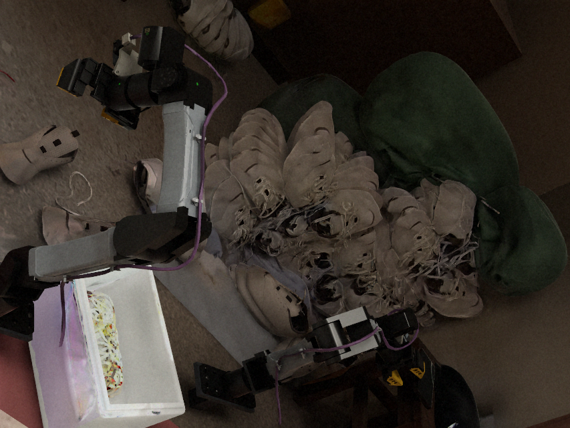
**Of the two, pixel column 18, row 167 and the large green sack located at column 448, row 120, which one is farther back?
(A) pixel column 18, row 167 (B) the large green sack located at column 448, row 120**
(B) the large green sack located at column 448, row 120

**distance from camera to pixel column 176, row 289?
(A) 10.4 feet (B) 5.0 feet (C) 7.2 feet (D) 15.0 feet**
(C) 7.2 feet

**If I drew a straight line from the large green sack located at column 448, row 120 to pixel column 394, row 63, how long would it be?
(A) 0.9 feet (B) 1.7 feet (C) 3.2 feet**
(A) 0.9 feet

**Check if pixel column 433, row 23 is closer to camera than pixel column 179, row 20.
(A) Yes (B) No**
(B) No

**How much is the distance from pixel column 18, row 167 to pixel column 433, row 23?
(A) 19.7 feet (B) 11.3 feet (C) 6.5 feet**
(C) 6.5 feet

**how far is it pixel column 176, row 289 to pixel column 276, row 231
(A) 3.4 feet (B) 5.1 feet (C) 2.3 feet (D) 1.5 feet**
(D) 1.5 feet

**Work out how far pixel column 309, row 27 is from pixel column 179, row 20.
(A) 2.2 feet (B) 1.2 feet**
(A) 2.2 feet

